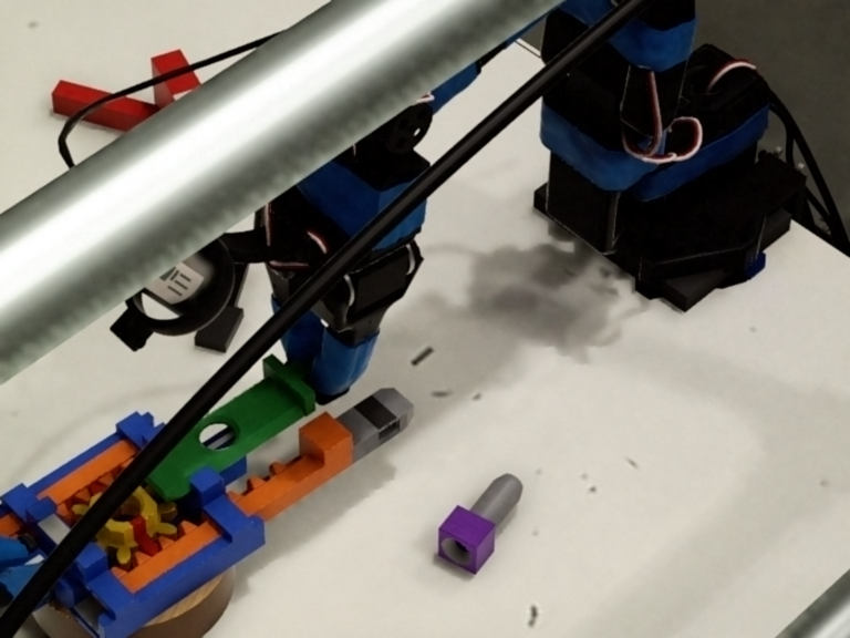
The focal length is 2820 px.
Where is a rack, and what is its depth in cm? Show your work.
Location: (322, 438)
Edges: (303, 425), (336, 475)
Size in the image = sqrt((336 - 303)**2 + (475 - 425)**2) = 60 px
Physical size ~ 2.7 cm
Depth = focal length * physical size / size in the image = 2820 * 2.7 / 60 = 126.9 cm
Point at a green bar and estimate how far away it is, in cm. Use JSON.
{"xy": [265, 412], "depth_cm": 123.1}
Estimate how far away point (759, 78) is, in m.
1.354
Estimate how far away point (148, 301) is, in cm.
135.4
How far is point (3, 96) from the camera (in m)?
1.448
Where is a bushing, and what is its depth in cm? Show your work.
Location: (484, 517)
Edges: (453, 563), (499, 476)
Size in the image = sqrt((499 - 453)**2 + (563 - 476)**2) = 98 px
Physical size ~ 4.5 cm
Depth = focal length * physical size / size in the image = 2820 * 4.5 / 98 = 129.5 cm
